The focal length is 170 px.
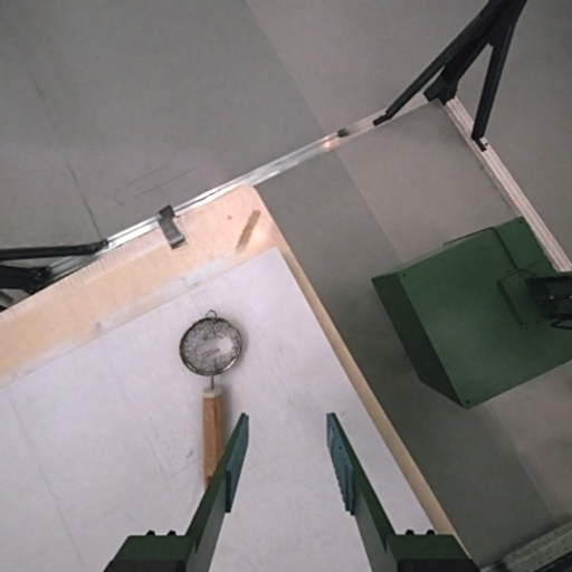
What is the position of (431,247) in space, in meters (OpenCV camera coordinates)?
(0.736, -0.195, 0.855)

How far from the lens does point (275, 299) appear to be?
0.22m

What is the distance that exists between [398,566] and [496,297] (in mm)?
879

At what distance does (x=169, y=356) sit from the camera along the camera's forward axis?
21.3cm

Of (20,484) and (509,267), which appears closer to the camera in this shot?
(20,484)

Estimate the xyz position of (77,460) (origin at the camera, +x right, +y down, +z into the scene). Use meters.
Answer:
(-0.251, 0.211, 0.204)

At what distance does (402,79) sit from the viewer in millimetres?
931

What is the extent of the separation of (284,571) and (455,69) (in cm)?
169.7

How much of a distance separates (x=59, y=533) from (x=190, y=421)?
0.636 ft

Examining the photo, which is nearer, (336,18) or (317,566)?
(317,566)

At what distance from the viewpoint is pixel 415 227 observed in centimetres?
86.4

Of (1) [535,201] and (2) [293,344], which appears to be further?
(1) [535,201]

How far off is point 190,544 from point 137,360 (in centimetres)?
21.5

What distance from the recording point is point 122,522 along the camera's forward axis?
0.20m

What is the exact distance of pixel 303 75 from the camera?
0.94 metres

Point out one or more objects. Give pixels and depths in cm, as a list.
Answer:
- wooden handled mesh strainer (216, 428): 19.0 cm

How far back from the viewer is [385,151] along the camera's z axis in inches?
35.37

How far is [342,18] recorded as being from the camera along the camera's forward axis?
964 mm
